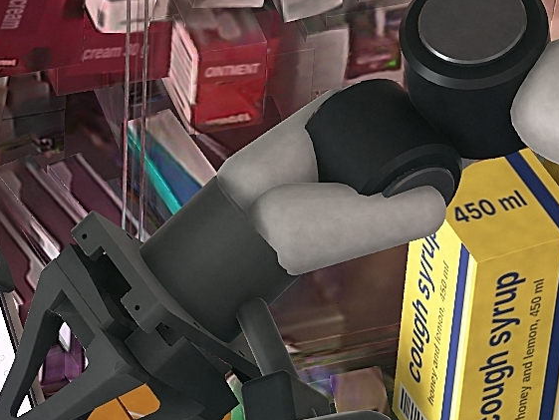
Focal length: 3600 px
Which of the two, the tall yellow box at <467, 328> or the spot at <174, 317>, is further from the camera? Answer in a sentence.
The farther one is the tall yellow box at <467, 328>.

nearer the camera? the spot at <135, 342> or the spot at <78, 360>
Answer in a sentence.
The spot at <135, 342> is nearer.

Quick sanity check: the spot at <537, 356> more than 1 meter out from the camera?
yep

Give the depth of the spot at <165, 389> relative to the camera. Use m. Tell me briefly.
Estimated at 1.56 meters.

What distance is the spot at <5, 228> from the camera at? Use m. Tell me briefly.
About 1.96 meters.

How far apart are the spot at <174, 317> and the spot at <537, 356> in real space, point to point? Use m. Tell me briefly.
roughly 0.45 meters

Please estimate how far the tall yellow box at <467, 328> lies from the spot at <135, 342>. Use m. Tell me briefly.
About 0.39 meters apart.

